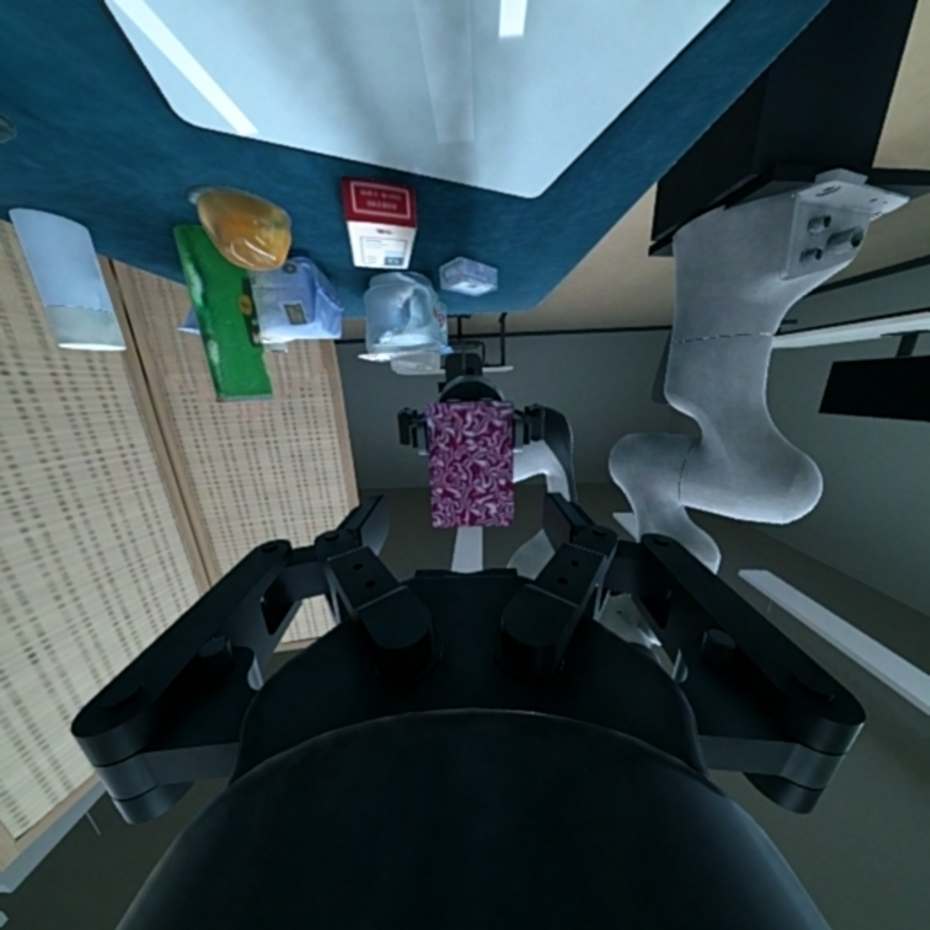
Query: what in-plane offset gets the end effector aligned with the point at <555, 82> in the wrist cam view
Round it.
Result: Right: 0.06 m, up: 0.25 m
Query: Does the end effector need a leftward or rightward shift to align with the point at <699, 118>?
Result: Right
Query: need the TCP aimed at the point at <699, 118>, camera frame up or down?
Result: Up
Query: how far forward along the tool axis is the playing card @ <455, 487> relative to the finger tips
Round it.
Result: 0.05 m
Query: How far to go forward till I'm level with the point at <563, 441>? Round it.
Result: 0.26 m
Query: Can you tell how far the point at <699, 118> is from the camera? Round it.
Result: 0.22 m
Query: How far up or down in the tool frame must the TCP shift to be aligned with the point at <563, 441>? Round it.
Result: Down: 0.02 m
